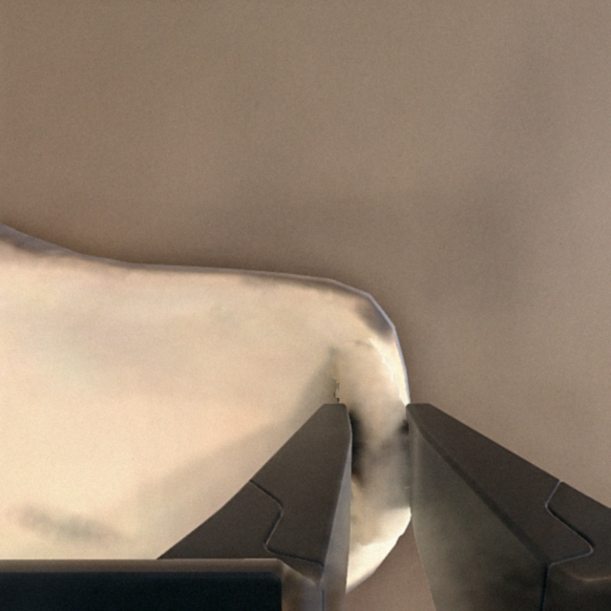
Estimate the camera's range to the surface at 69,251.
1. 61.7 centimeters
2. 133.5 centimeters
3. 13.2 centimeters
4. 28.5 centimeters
3
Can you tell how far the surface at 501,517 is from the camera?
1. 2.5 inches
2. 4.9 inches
1
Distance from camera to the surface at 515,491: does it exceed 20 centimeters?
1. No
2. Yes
1
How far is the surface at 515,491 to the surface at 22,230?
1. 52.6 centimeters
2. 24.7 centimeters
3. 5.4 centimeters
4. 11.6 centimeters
4
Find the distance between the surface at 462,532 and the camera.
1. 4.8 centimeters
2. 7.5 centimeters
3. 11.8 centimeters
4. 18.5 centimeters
2
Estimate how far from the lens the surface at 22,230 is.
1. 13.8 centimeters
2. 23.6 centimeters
1
